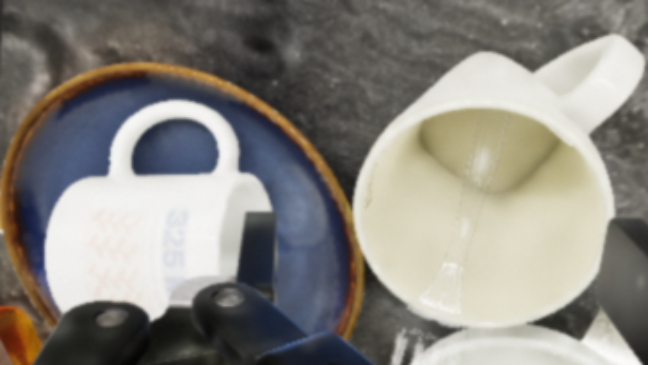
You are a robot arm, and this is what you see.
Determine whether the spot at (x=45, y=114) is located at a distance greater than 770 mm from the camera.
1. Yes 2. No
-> 2. No
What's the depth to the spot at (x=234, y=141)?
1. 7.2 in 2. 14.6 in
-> 2. 14.6 in
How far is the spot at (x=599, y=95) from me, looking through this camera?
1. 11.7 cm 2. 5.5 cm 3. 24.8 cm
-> 3. 24.8 cm
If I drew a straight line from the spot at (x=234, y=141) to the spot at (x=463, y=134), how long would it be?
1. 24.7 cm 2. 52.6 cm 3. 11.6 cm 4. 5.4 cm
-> 3. 11.6 cm
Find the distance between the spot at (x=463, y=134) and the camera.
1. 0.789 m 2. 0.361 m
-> 2. 0.361 m
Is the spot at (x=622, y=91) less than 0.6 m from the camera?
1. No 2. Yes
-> 2. Yes
